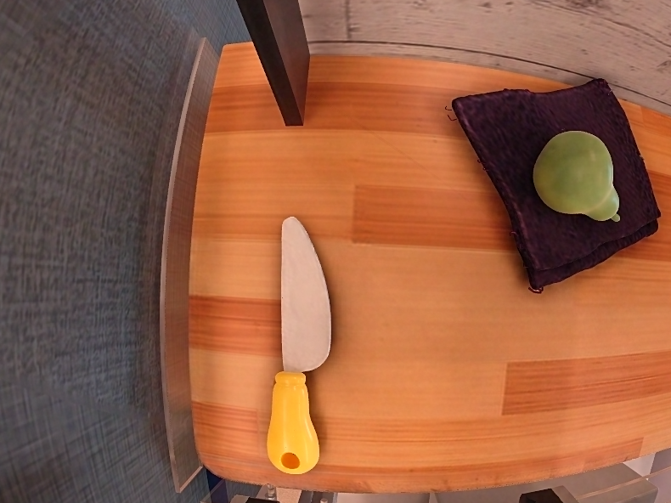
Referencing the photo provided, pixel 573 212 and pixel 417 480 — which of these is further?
pixel 417 480

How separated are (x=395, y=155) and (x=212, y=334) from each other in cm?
13.4

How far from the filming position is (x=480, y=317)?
0.169 metres

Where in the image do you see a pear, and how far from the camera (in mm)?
(574,166), 121 mm

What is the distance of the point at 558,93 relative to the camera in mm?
159

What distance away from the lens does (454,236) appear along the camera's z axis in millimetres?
174

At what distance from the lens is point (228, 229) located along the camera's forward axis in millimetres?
184

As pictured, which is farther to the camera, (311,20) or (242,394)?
(242,394)

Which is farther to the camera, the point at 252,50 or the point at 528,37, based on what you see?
the point at 252,50

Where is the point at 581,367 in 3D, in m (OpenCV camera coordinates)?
(0.137, 0.065, 0.161)

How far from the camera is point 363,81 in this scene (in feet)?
0.605

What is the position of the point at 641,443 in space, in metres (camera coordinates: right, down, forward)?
(0.200, 0.127, 0.151)

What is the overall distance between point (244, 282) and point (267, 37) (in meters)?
0.118

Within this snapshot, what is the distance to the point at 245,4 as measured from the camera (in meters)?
0.089

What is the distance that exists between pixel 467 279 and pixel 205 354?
14.4cm

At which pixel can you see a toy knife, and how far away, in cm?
(294, 432), 15.6 cm

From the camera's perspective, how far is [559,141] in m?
0.131

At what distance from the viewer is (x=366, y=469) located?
0.168m

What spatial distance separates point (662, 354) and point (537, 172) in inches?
6.16
